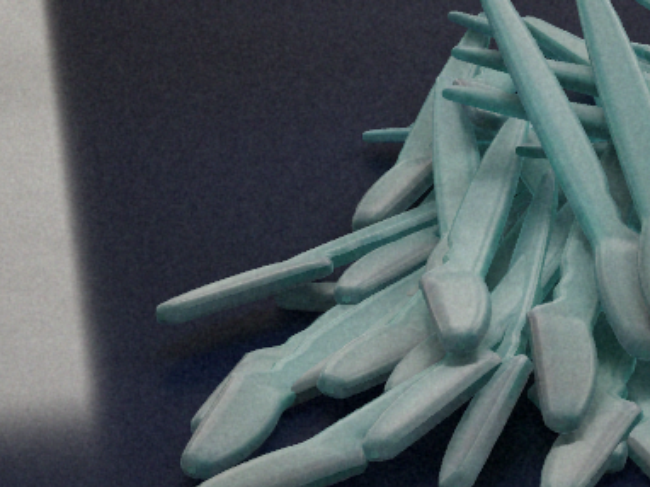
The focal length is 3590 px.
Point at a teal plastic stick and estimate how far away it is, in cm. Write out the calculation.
Position in the image: (575, 300)
Edge pixels: (526, 322), (593, 326)
Span in the image = sqrt((593 - 526)^2 + (326 - 322)^2) = 67 px
Real span ≈ 1.3 cm
Depth = focal length * real span / span in the image = 3590 * 1.3 / 67 = 69.7 cm
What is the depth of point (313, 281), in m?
0.75
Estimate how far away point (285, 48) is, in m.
0.93
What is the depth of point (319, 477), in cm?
63.5
